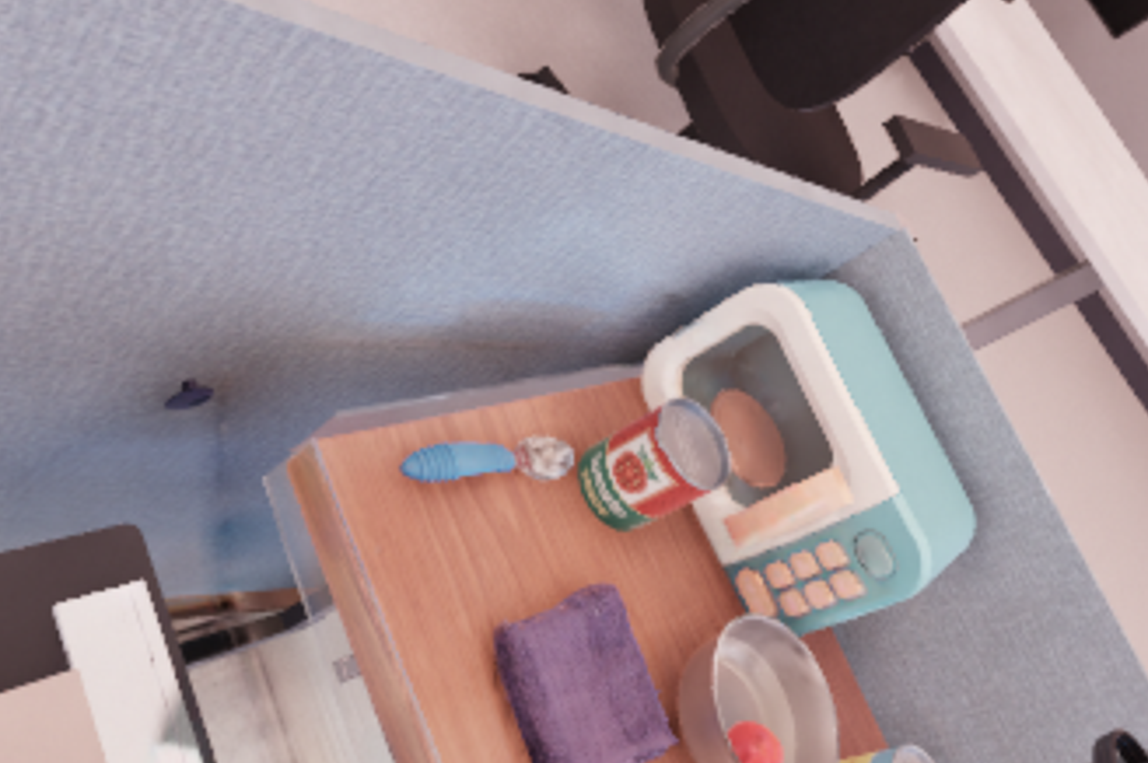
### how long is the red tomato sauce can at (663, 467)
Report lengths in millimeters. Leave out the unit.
102

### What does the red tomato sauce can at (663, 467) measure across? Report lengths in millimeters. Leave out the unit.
63

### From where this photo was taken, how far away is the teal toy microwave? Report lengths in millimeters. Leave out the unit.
669

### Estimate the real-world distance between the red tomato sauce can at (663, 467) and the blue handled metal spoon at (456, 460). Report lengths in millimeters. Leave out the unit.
131

